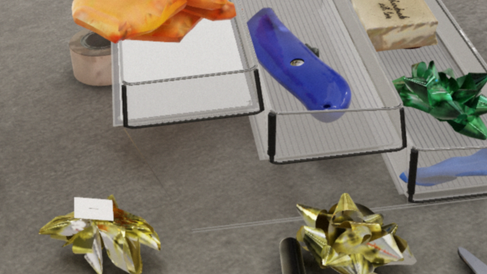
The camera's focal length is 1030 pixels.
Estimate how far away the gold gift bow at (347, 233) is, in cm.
53.1
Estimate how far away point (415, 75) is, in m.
0.64
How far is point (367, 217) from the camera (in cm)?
53.7
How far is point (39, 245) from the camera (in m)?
0.58
